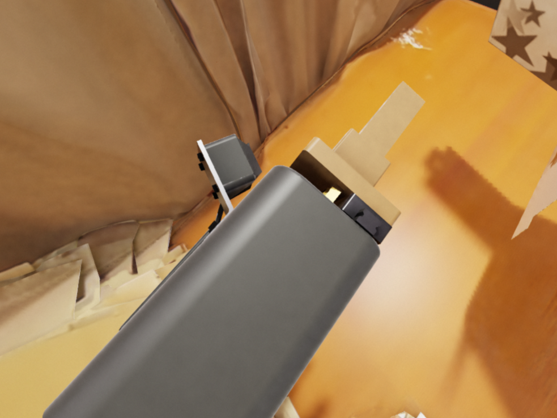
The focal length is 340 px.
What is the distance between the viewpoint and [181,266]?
3.72 inches

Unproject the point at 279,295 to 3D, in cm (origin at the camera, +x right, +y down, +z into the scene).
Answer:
(0.1, 2.3, 9.1)

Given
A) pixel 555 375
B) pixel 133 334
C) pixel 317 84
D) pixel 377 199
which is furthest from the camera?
pixel 317 84

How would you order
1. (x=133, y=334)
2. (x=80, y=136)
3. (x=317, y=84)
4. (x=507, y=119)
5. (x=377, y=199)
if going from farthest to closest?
(x=317, y=84) > (x=507, y=119) > (x=80, y=136) > (x=377, y=199) > (x=133, y=334)

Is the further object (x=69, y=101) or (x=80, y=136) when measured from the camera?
(x=80, y=136)

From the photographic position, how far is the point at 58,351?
1.477 ft

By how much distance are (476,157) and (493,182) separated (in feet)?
0.184

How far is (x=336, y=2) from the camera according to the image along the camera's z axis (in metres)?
0.580

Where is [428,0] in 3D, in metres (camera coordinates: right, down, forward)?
(0.363, -0.501, 0.796)

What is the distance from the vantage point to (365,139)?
0.131m

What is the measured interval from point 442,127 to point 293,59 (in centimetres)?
32.0

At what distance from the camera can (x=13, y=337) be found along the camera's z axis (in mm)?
482

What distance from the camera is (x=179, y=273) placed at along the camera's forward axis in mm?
92

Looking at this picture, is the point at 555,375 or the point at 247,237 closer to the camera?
the point at 247,237

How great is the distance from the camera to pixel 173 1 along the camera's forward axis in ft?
1.266

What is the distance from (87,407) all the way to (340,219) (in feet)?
0.253

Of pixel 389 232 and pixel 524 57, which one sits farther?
pixel 389 232

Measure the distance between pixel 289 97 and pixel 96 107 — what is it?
0.418m

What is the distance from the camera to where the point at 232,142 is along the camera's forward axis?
157 millimetres

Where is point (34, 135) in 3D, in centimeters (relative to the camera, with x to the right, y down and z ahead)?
(-24.1, -7.2, 34.7)

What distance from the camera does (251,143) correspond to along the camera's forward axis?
2.217 feet

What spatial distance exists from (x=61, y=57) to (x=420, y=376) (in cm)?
59.7

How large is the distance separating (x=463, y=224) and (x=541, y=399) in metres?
0.268
